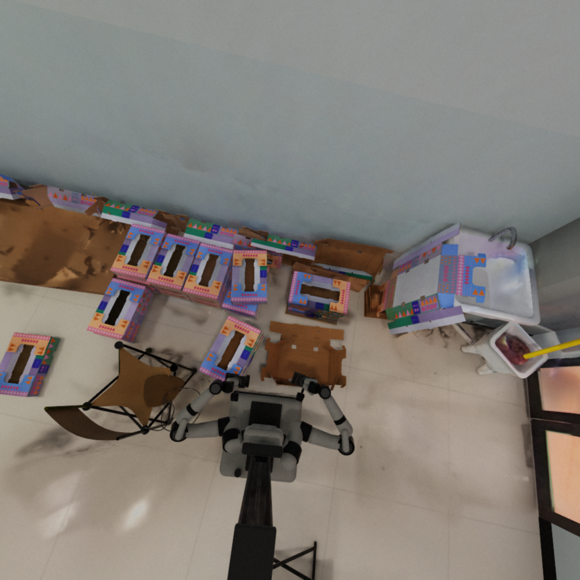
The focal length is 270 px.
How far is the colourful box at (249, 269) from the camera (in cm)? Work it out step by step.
Real size ≈ 40.5 cm
Edge pixels: (249, 250), (249, 304)
Size in pixels = 304 − 250 = 54 px
Depth = focal length × real size / size in pixels = 270 × 40.5 / 54 = 202.5 cm
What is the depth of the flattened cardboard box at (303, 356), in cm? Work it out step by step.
Real size ≈ 54.2 cm
Edge pixels: (267, 352), (342, 361)
Size in pixels = √((342 − 267)² + (361 − 352)²) = 76 px
Depth = focal length × real size / size in pixels = 270 × 54.2 / 76 = 192.6 cm
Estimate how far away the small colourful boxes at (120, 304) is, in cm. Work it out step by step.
Real size ≈ 39.4 cm
Edge pixels: (107, 335), (131, 282)
Size in pixels = √((131 − 107)² + (335 − 282)²) = 58 px
Depth = focal length × real size / size in pixels = 270 × 39.4 / 58 = 183.4 cm
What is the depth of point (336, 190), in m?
1.576
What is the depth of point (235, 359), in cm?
173.2
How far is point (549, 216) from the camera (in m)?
1.425
